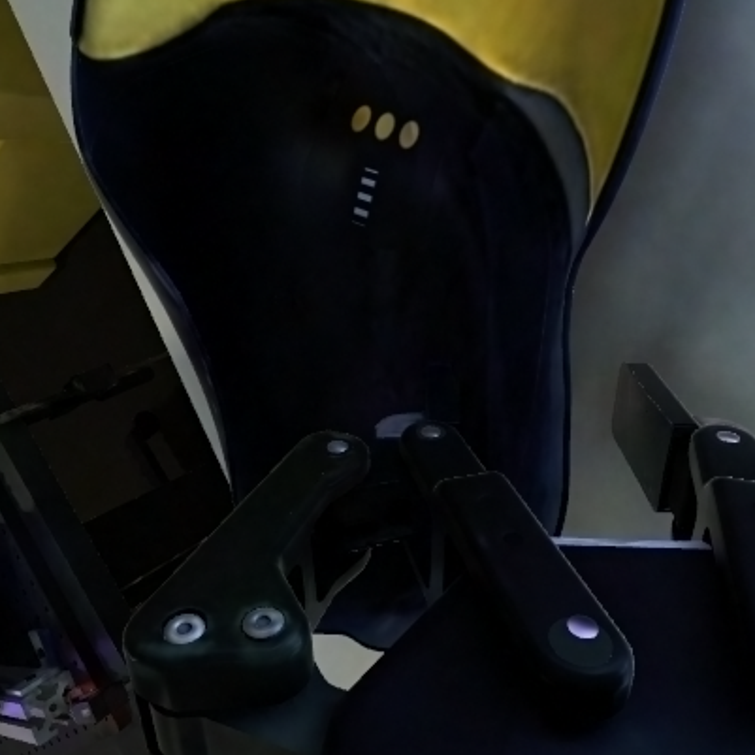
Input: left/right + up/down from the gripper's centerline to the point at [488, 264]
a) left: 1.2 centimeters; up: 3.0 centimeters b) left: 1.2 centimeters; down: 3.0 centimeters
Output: a
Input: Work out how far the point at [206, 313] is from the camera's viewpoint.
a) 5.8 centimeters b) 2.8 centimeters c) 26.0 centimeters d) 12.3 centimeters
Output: c
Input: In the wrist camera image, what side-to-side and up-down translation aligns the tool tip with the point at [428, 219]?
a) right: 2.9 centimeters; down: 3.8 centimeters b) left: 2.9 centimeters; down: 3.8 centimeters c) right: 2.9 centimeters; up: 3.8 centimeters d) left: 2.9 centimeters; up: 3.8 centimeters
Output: d
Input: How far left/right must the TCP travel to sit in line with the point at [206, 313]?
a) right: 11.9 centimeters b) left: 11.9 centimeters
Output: b
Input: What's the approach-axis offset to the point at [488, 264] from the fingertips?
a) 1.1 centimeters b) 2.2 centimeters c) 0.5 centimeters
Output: b
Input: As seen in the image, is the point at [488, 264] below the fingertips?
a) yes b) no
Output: b
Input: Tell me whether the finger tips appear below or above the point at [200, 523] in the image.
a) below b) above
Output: b
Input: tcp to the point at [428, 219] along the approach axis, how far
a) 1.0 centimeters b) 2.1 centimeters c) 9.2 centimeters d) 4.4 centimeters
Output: d
